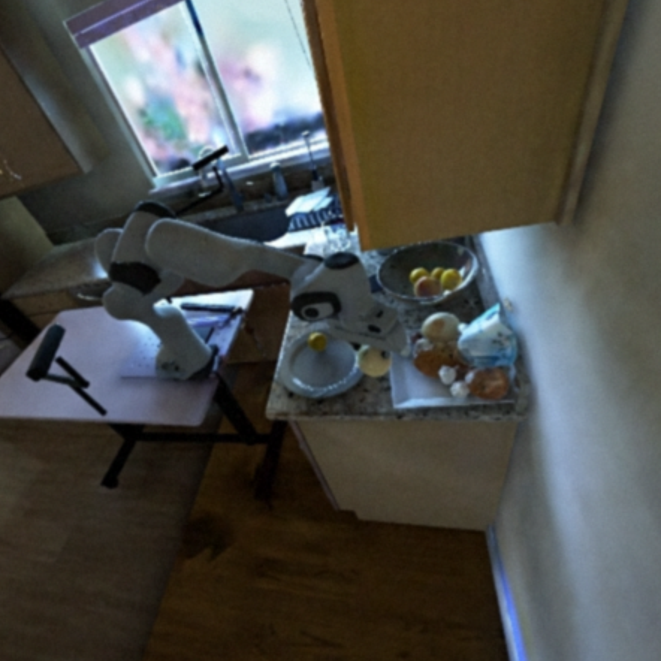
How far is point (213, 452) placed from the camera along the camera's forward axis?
6.669ft

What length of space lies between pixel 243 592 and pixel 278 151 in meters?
2.221

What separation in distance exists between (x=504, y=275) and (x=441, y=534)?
3.722 feet

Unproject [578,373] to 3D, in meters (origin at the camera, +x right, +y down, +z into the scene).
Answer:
(0.370, 0.066, 0.623)

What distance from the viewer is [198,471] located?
1959 mm

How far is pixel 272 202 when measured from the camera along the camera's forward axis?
82.99 inches

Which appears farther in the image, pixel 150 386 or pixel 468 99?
pixel 150 386

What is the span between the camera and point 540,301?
760 mm

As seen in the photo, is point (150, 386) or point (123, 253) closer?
point (123, 253)

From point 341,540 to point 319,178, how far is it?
1815 millimetres

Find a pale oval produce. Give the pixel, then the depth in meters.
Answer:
(447, 326), 1.021 meters

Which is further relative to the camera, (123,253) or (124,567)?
(124,567)

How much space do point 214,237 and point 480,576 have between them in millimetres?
1557

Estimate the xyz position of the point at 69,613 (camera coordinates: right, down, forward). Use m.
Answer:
(-1.253, 1.350, 1.536)

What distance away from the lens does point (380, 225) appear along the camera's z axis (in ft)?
2.073

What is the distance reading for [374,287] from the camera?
52.79 inches

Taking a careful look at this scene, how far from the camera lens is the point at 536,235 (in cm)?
75.3

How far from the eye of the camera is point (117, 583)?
1.601m
